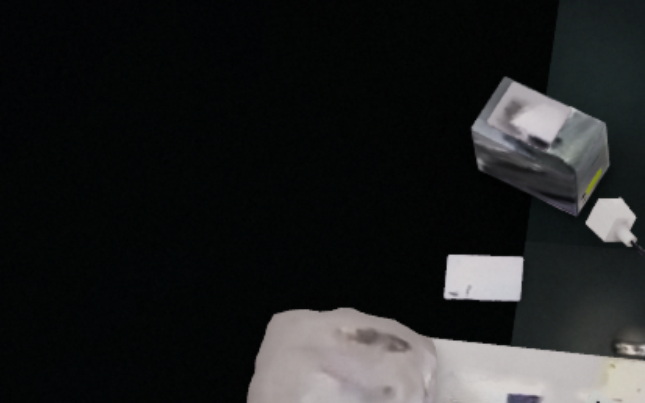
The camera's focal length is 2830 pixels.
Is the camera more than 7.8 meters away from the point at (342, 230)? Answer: no
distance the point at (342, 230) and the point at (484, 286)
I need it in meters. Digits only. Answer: 0.27
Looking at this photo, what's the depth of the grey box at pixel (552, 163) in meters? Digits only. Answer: 4.59
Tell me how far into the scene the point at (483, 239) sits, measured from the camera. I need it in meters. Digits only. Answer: 4.70
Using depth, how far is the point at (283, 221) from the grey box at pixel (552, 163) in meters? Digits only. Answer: 0.48
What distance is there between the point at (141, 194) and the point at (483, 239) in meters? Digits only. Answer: 0.59
